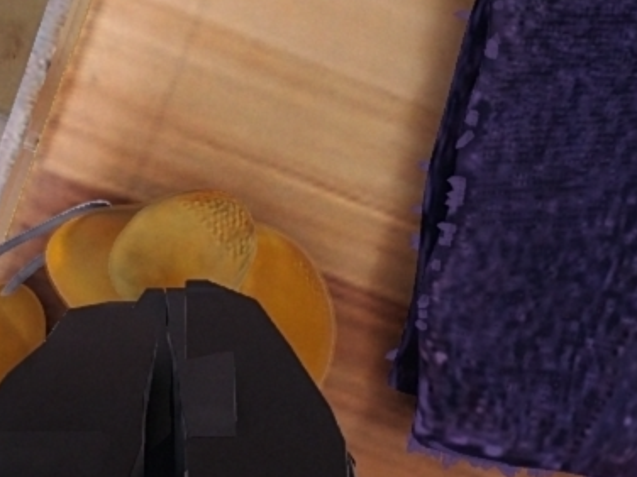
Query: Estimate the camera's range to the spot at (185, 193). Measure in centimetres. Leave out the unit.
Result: 14.4
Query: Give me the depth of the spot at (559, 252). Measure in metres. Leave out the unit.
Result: 0.153
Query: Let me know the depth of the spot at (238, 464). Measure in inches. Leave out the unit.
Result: 3.4
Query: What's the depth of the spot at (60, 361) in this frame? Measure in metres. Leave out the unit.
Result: 0.102
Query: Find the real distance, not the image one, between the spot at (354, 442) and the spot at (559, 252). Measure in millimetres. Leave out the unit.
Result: 49
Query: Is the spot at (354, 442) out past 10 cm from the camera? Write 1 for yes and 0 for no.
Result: 1
